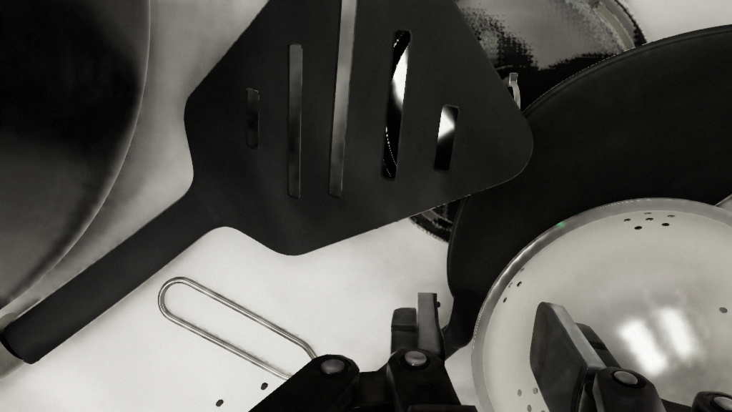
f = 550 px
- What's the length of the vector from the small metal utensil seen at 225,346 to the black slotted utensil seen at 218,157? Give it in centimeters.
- About 7.5 cm.
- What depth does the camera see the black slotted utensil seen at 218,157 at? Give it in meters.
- About 0.193 m.
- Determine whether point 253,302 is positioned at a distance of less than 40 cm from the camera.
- Yes.
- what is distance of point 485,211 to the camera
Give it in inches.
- About 7.0 in.
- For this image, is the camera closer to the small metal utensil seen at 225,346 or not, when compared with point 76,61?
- No.
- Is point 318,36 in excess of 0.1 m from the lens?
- Yes.
